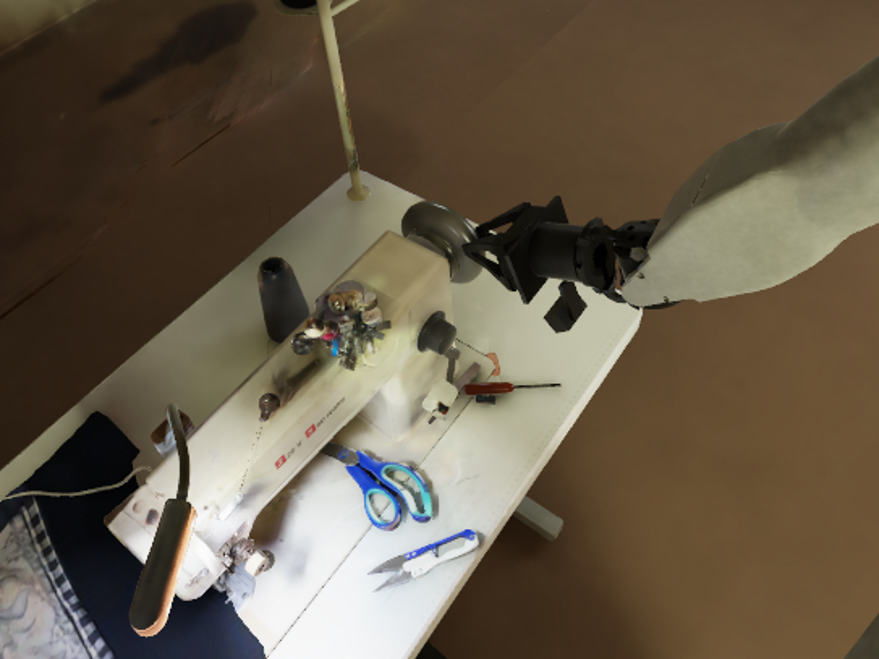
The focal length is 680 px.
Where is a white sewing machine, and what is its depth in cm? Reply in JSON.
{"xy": [235, 476], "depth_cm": 60.9}
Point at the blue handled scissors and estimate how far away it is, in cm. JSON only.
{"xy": [379, 471], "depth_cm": 81.5}
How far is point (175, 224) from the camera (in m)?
2.300
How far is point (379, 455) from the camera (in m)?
0.844
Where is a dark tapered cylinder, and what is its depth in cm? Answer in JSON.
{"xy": [288, 297], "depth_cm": 90.7}
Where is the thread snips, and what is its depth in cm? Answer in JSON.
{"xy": [420, 567], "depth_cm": 74.7}
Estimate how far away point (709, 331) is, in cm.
184.4
